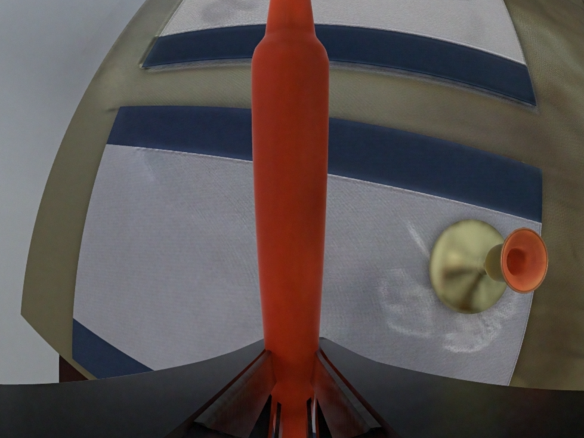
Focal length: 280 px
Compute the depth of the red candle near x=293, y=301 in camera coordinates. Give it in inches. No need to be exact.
2
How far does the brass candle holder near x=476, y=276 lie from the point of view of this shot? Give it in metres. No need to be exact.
0.16
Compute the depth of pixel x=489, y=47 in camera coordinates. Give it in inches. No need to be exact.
8
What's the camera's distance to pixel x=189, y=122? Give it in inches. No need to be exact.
10
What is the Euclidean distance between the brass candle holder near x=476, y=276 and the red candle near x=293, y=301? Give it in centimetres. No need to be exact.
17
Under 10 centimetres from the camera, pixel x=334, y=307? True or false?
False.
